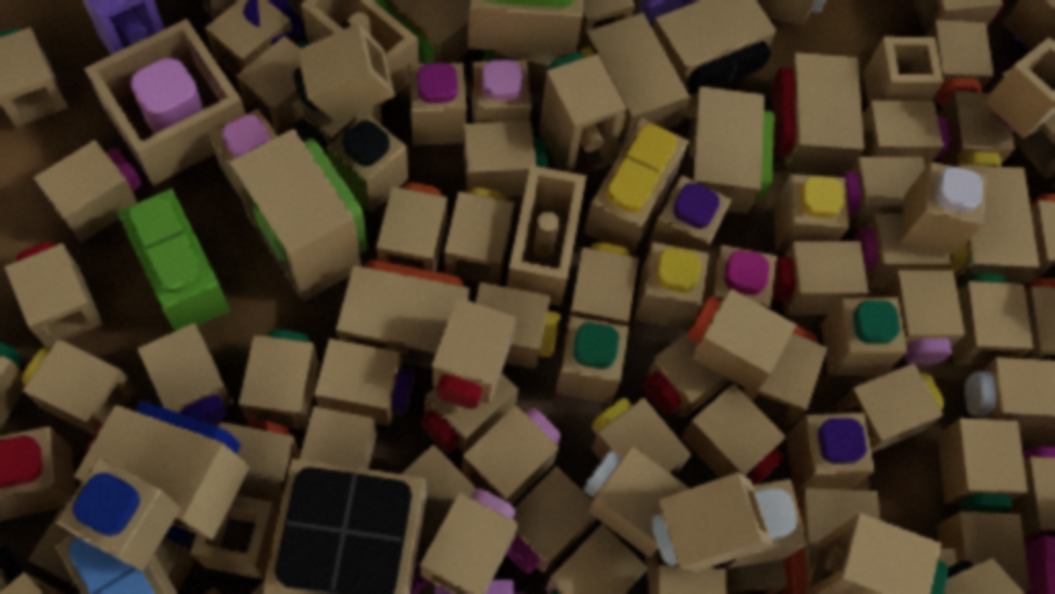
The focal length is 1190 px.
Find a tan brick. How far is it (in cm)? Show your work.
Pixel: (744, 345)
Endpoints: (697, 315), (778, 360)
Size in pixels = √((778 - 697)² + (360 - 315)²) = 93 px
Actual size ≈ 1.2 cm
Distance = focal length × actual size / size in pixels = 1190 × 1.2 / 93 = 15.4 cm
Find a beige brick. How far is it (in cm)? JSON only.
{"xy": [112, 526], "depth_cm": 12.1}
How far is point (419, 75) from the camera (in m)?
0.167
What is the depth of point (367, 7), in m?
0.171
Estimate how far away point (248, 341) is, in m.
0.163
